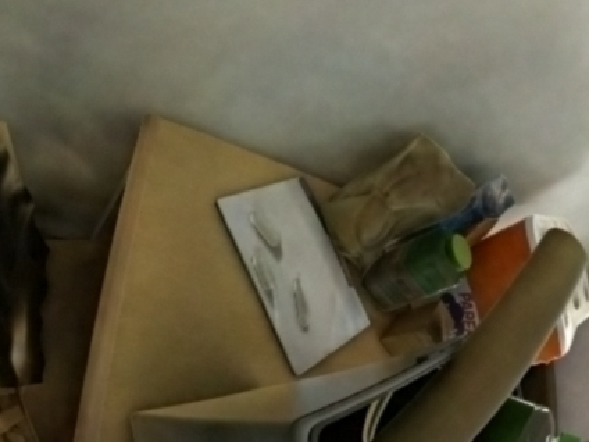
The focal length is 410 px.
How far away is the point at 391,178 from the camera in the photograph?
0.651 metres

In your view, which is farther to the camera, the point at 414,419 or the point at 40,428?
the point at 40,428

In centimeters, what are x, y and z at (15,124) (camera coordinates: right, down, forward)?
(-50.1, -17.5, 61.5)

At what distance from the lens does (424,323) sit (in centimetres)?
66.4

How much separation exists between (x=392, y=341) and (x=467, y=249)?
0.668 ft

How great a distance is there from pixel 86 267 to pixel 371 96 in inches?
24.27

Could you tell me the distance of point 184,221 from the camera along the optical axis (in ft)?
1.894

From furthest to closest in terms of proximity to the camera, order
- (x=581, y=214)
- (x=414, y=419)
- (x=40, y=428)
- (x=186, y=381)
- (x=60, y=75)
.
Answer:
(x=581, y=214), (x=40, y=428), (x=60, y=75), (x=186, y=381), (x=414, y=419)

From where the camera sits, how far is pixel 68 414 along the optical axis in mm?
618

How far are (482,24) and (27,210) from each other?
0.674 meters

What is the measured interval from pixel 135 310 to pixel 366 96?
44.3 cm

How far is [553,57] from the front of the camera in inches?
19.95

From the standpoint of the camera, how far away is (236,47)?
0.510 m

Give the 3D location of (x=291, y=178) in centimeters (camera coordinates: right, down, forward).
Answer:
(-0.6, -7.6, 74.2)

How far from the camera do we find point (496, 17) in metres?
0.457

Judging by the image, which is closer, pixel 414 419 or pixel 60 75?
pixel 414 419

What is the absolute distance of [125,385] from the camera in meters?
0.442
